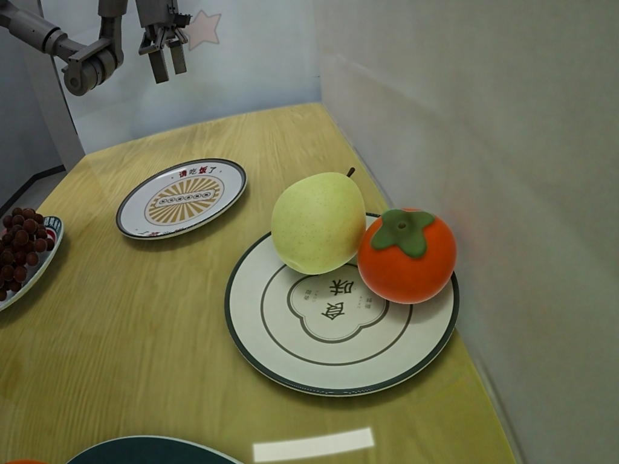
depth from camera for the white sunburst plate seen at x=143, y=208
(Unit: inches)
about 14.8 inches
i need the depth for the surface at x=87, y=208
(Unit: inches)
about 16.3 inches
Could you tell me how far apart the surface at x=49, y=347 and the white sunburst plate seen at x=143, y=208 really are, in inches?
about 8.5 inches
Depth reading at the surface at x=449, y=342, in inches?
about 7.9 inches
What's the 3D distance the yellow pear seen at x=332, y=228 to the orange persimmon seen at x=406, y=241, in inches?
about 2.0 inches
